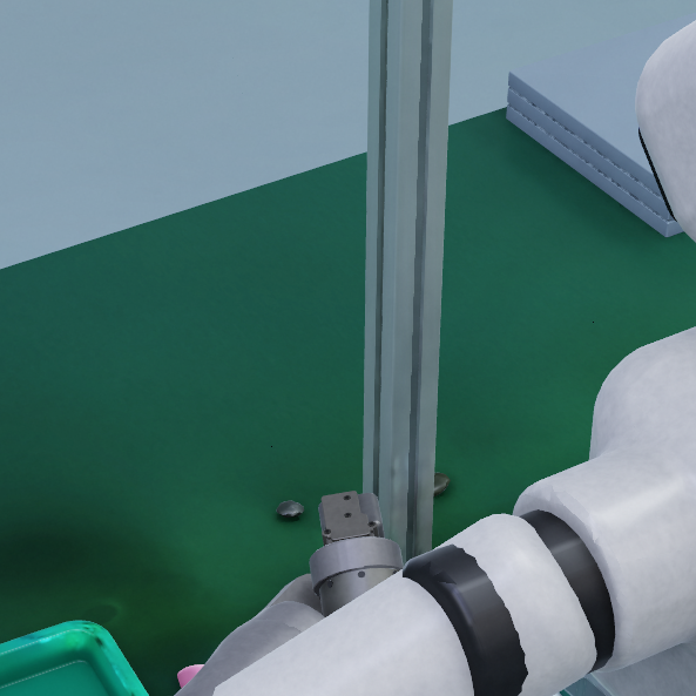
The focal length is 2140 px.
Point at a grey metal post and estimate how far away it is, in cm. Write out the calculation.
Position in the image: (399, 304)
Opposite edges: (365, 273), (442, 276)
Size in the image = sqrt((442 - 365)^2 + (276 - 273)^2) = 77 px
Physical size ≈ 5.8 cm
Depth = focal length * physical size / size in the image = 2140 * 5.8 / 77 = 161.2 cm
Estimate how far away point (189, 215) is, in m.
2.257
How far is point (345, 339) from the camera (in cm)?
207.7
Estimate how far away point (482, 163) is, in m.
2.328
